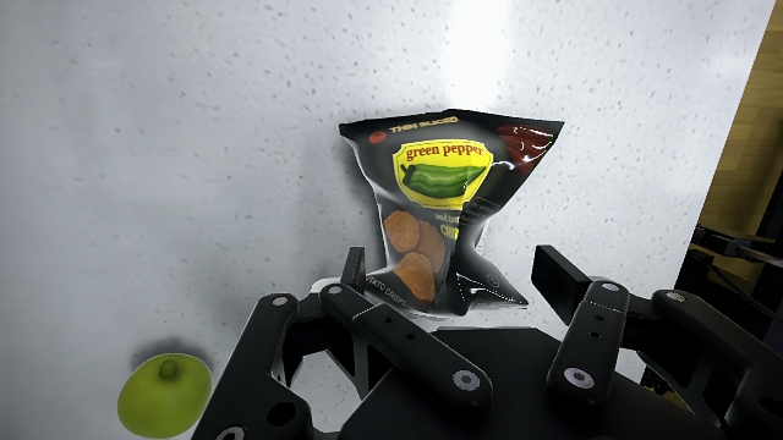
Operator: Forward gap along the tool axis between gripper tips and the green fruit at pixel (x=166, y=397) in mm?
Robot: 7 mm.
Operator: How far is pixel (x=202, y=138) beyond where the jaws currently end, along the gripper axis in mm?
Robot: That'd be 57 mm.
Operator: Give the lateral move that would center the gripper on the green fruit. In mm, please.
Robot: That's 184 mm left.
Operator: Could you say whether pixel (x=74, y=144) or pixel (x=356, y=42) is closer to the end effector tips?
Robot: Nearer: pixel (x=356, y=42)
